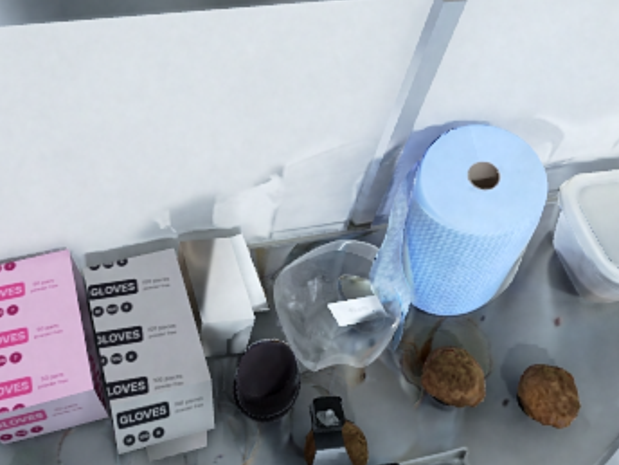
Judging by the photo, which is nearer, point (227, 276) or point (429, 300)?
point (227, 276)

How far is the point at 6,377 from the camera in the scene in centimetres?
76.1

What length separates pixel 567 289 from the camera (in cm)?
99.0

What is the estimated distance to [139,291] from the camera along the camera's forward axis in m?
0.832

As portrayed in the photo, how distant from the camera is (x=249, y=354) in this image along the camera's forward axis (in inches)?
30.53

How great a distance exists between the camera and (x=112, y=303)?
2.690 feet

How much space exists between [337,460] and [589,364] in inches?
18.70

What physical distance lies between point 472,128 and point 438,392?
314 millimetres

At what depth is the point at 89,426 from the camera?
31.57 inches

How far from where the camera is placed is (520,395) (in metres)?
0.845

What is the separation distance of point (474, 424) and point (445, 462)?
0.063m

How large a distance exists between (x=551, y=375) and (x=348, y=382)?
0.805ft

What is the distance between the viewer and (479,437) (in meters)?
0.857

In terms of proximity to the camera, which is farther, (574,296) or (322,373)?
(574,296)

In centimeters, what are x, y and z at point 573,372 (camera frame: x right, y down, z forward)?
(34.4, 18.2, 92.1)

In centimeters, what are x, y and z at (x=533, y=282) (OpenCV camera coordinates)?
(31.4, 7.0, 98.9)
